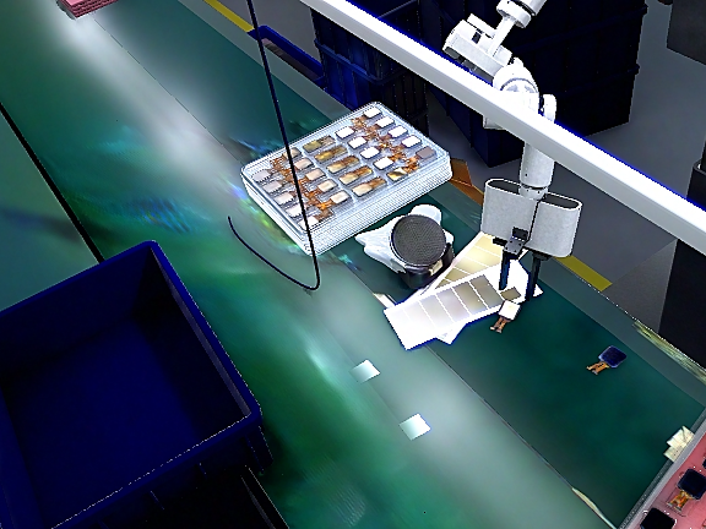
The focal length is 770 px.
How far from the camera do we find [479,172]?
2.846m

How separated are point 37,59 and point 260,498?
1802 mm

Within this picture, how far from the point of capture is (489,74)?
1.398 metres

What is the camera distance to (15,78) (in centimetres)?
232.0

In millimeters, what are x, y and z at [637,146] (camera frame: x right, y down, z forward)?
(1048, -435, 2815)

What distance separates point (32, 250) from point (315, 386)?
0.802 meters

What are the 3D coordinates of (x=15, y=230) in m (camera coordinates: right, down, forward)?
(-0.794, -0.079, 1.813)

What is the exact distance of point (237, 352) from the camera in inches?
57.43

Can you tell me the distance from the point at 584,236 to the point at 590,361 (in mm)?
1294

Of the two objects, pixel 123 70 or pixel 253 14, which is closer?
pixel 253 14

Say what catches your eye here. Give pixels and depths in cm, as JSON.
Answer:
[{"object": "sticker sheet", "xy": [432, 322], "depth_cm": 143.0}, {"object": "tray", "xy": [360, 151], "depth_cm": 173.3}, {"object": "dark cylinder", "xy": [430, 252], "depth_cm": 148.9}]

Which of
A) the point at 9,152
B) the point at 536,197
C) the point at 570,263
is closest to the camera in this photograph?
the point at 536,197

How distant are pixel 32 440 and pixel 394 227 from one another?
0.769 meters

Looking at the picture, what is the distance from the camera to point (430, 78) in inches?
29.08

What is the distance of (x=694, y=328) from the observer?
167.4cm

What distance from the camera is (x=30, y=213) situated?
6.070 ft

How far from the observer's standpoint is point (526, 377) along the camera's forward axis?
4.342 ft

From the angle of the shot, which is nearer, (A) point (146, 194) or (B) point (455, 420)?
(B) point (455, 420)
